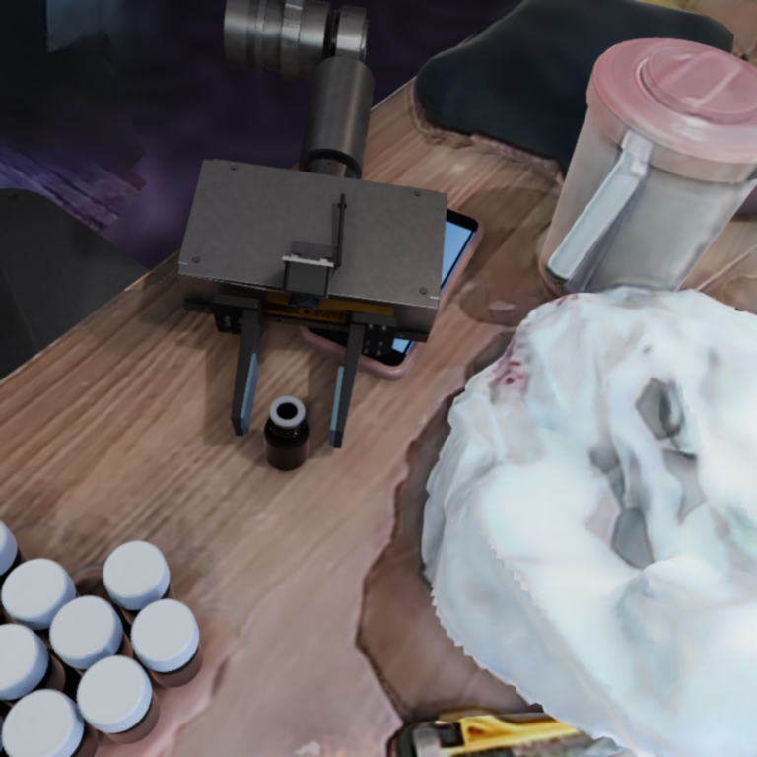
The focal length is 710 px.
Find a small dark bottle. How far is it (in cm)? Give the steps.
Pixel: (286, 428)
Endpoints: (264, 433), (309, 433)
Apparent size = 309 − 264 = 45 px
Real size ≈ 2.4 cm
Distance from the camera = focal length × real size / apparent size = 710 × 2.4 / 45 = 37.9 cm
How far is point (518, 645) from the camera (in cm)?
29.5
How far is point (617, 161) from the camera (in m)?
0.400
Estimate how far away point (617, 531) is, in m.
0.404
